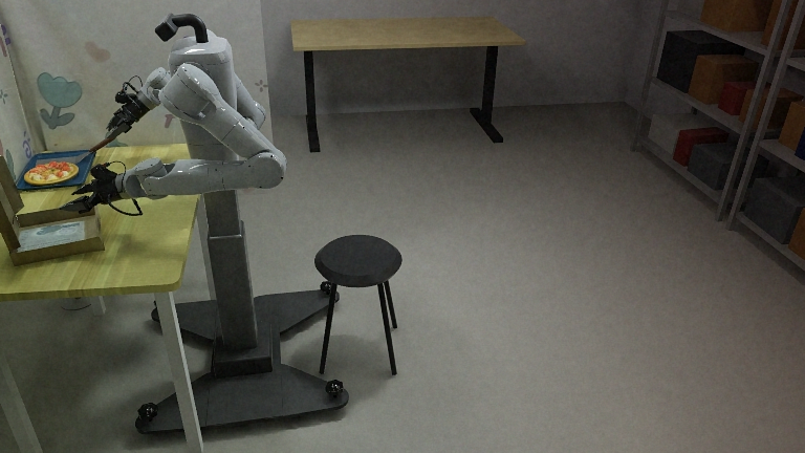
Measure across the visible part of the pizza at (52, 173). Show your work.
Actual span ≈ 17.3 cm
Edge pixels: (26, 173), (77, 173)
Apparent span = 77 - 26 = 51 px
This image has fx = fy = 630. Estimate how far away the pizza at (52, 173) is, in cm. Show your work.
Depth = focal length · actual span / apparent span = 630 · 17.3 / 51 = 213.7 cm
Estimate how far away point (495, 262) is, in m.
3.13
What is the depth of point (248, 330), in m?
2.29
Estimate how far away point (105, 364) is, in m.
2.45
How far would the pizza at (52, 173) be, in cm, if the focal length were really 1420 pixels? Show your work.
Depth = focal length · actual span / apparent span = 1420 · 17.3 / 51 = 481.7 cm
